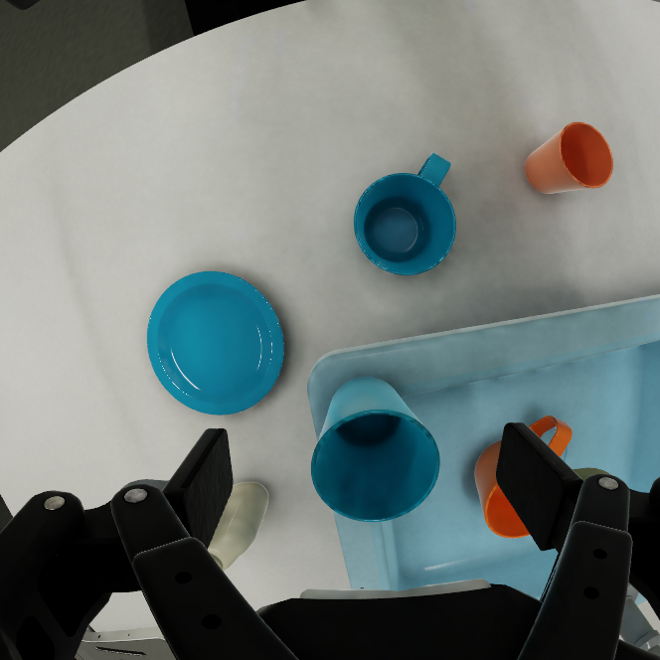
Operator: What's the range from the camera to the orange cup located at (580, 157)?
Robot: 19.9 centimetres
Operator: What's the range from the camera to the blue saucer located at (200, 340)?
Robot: 25.2 centimetres
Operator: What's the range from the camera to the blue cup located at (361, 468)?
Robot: 14.8 centimetres
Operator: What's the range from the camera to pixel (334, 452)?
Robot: 14.7 centimetres
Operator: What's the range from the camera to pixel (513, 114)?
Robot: 22.2 centimetres
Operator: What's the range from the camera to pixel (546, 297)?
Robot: 24.3 centimetres
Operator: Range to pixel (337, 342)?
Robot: 25.3 centimetres
